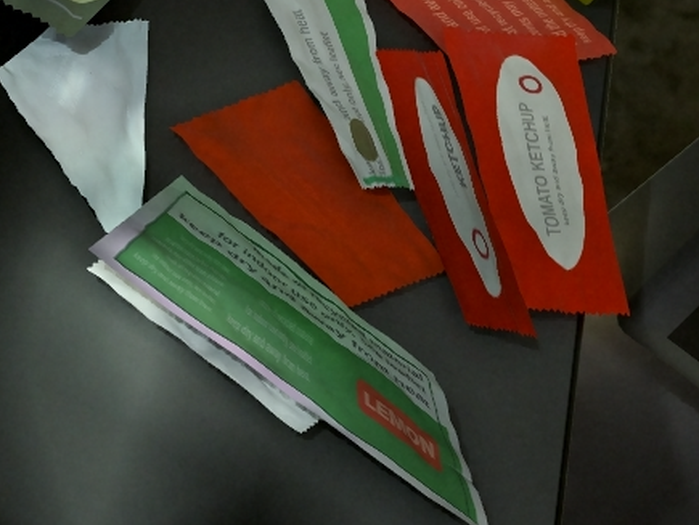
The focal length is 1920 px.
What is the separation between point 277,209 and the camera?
364 millimetres

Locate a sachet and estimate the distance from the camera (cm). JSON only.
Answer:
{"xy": [97, 100], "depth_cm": 34.9}

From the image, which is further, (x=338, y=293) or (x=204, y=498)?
(x=338, y=293)

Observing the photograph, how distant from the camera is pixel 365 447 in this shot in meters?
0.337

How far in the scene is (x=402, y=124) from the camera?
0.404 m

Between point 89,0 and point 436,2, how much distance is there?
4.15 inches

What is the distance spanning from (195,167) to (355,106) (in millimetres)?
47

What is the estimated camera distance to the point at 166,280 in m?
0.326

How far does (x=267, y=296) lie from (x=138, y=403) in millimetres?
33

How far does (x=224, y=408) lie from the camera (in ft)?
1.086

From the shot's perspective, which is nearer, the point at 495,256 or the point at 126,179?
the point at 126,179

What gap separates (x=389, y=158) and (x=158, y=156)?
56mm

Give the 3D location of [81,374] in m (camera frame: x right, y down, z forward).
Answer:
(-0.044, 0.019, 0.315)

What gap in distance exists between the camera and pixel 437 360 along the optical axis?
373mm

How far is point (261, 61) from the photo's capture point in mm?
390

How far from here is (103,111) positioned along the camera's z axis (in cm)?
34.8

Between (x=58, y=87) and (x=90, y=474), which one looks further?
(x=58, y=87)

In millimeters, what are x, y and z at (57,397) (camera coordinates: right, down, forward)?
(-47, 22, 310)
